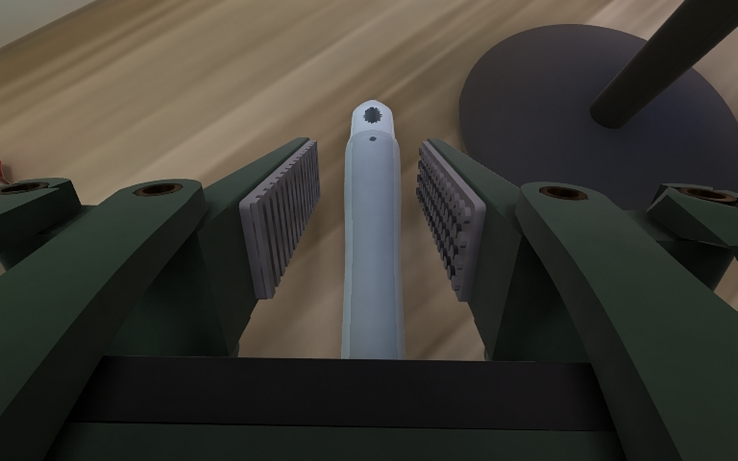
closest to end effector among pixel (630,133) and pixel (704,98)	pixel (630,133)
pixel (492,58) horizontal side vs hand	right
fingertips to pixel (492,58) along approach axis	7.9 centimeters
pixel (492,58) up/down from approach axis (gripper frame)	4.3 centimeters up
